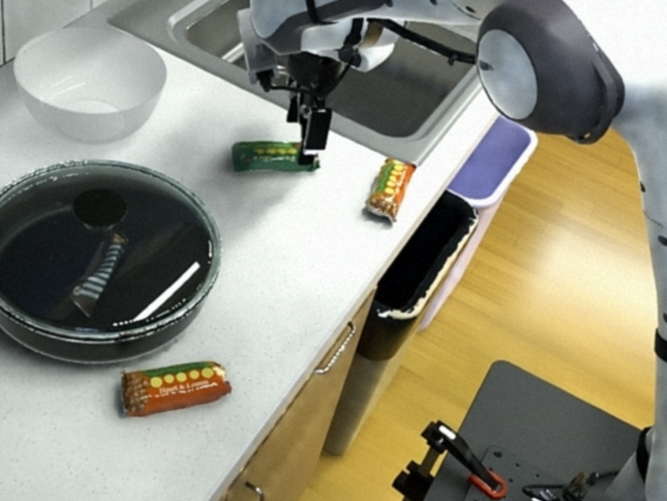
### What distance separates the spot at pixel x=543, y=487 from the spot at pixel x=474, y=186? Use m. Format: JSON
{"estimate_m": 1.32}

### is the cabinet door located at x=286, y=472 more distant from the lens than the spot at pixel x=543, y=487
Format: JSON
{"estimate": true}

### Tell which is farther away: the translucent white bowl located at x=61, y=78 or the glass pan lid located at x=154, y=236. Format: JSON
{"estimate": "translucent white bowl"}

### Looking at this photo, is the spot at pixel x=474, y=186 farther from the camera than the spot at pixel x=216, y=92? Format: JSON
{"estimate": true}

